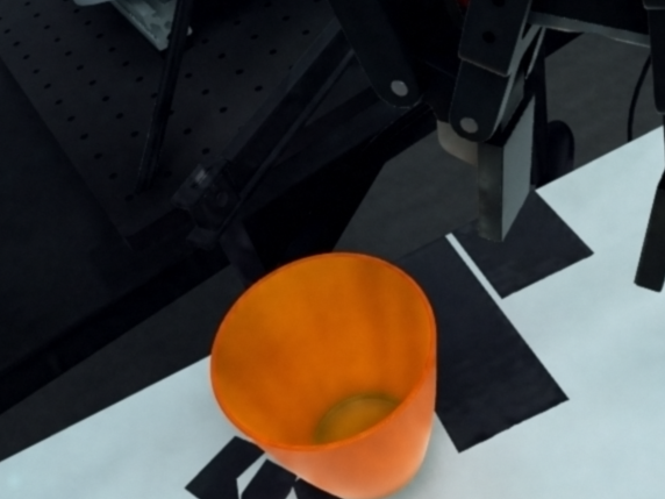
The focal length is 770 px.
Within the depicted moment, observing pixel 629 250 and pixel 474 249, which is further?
pixel 474 249

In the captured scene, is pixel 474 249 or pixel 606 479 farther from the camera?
pixel 474 249

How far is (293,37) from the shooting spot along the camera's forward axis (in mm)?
502

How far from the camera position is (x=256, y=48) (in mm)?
504

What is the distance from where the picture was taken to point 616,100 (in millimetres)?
1522

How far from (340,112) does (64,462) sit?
0.779ft

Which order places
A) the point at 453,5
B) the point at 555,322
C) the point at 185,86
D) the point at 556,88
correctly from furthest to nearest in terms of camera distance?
the point at 556,88
the point at 185,86
the point at 555,322
the point at 453,5

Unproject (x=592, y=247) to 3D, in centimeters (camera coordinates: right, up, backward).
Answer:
(12.1, 0.1, -35.5)

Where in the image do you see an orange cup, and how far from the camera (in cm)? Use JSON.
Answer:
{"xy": [310, 341], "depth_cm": 30.8}

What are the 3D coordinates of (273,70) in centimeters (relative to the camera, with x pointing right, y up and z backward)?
(-3.6, 11.1, -48.4)

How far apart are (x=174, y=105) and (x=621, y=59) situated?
134.6 centimetres

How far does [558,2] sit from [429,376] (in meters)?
0.132

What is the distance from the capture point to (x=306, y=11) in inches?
20.41

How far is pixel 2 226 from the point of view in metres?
0.471

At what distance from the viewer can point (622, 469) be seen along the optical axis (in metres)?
0.284

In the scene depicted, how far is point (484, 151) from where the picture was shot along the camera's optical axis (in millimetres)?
188

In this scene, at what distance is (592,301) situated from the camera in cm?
33.6

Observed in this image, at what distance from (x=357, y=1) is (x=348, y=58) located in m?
0.278
